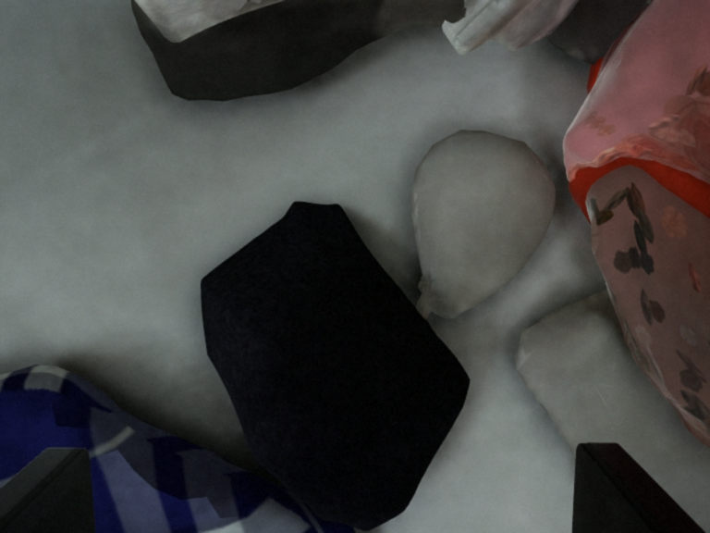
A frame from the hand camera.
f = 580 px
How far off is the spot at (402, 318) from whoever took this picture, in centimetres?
Around 15.9 centimetres.
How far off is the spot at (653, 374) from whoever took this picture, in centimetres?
Around 17.2 centimetres.
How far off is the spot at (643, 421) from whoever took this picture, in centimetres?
Around 18.4 centimetres.
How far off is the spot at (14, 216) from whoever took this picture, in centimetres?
Around 18.2 centimetres.
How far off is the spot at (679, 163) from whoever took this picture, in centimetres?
Around 14.9 centimetres.
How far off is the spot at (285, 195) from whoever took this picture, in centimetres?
Around 19.7 centimetres.
